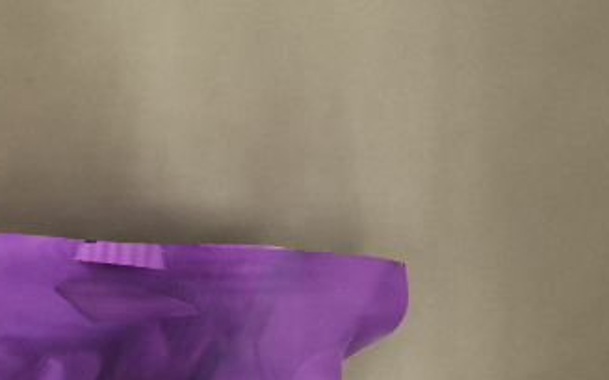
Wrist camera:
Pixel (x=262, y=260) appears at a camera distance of 4.9 inches.
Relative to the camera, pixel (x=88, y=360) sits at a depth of 5.1 inches.
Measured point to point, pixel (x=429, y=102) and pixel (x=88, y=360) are 2.6 inches apart.
